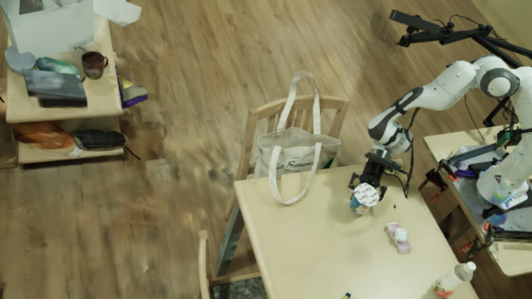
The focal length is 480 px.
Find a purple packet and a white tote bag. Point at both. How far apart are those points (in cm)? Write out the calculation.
Purple packet: pixel (395, 224), depth ≈ 184.4 cm
White tote bag: pixel (275, 154), depth ≈ 186.3 cm
Difference across the image ≈ 53.0 cm
Depth difference = 186.3 − 184.4 = 1.9 cm
Distance = √(difference across the image² + depth difference²) = √(53.0² + 1.9²) = 53.0 cm
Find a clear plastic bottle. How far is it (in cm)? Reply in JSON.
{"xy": [444, 283], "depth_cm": 166.4}
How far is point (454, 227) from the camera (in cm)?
218.8
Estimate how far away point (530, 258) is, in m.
1.878
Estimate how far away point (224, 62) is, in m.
3.379
